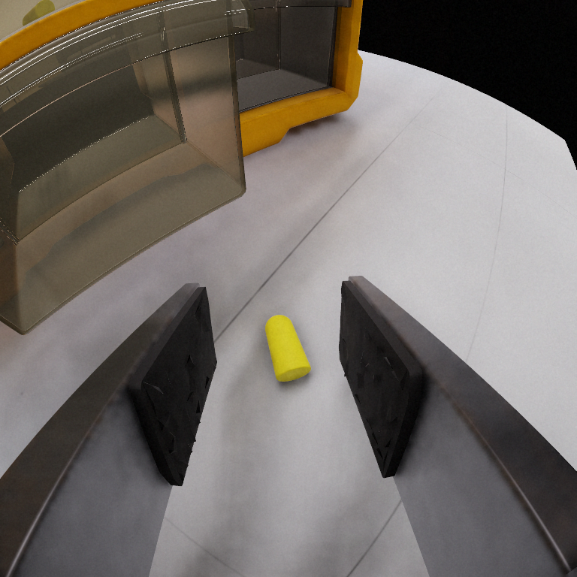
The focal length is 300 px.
<question>Range to the spot at (474,367)? Use a full sentence.</question>
<answer>Along the camera's viewing axis, the spot at (474,367) is 10.5 centimetres out.</answer>
<question>what's the real distance the spot at (120,284) to the yellow foam earplug near (283,338)
Use a full sentence.</question>
<answer>A string stretched from the spot at (120,284) to the yellow foam earplug near (283,338) would measure 8.5 centimetres.</answer>
<question>Distance of the spot at (521,299) relative to the spot at (240,470)? Use a full sentence.</question>
<answer>The segment joining the spot at (240,470) and the spot at (521,299) has a length of 15.4 centimetres.</answer>
<question>Tell me the distance from the camera to the yellow foam earplug near (283,338). Use a full sentence.</question>
<answer>Measured from the camera, the yellow foam earplug near (283,338) is 10.2 centimetres away.</answer>
<question>Using depth, how far is the spot at (257,238) from the spot at (45,333)? Use a full sentence.</question>
<answer>Going straight from the spot at (257,238) to the spot at (45,333) covers 11.9 centimetres.</answer>
<question>Give the 3D distance separating the spot at (279,249) and the spot at (474,367). Use a full sentence.</question>
<answer>Measured in 3D, the distance from the spot at (279,249) to the spot at (474,367) is 10.3 centimetres.</answer>
<question>What depth does the camera see the spot at (45,333) at? Use a full sentence.</question>
<answer>By my estimate, the spot at (45,333) is 11.2 centimetres from the camera.</answer>
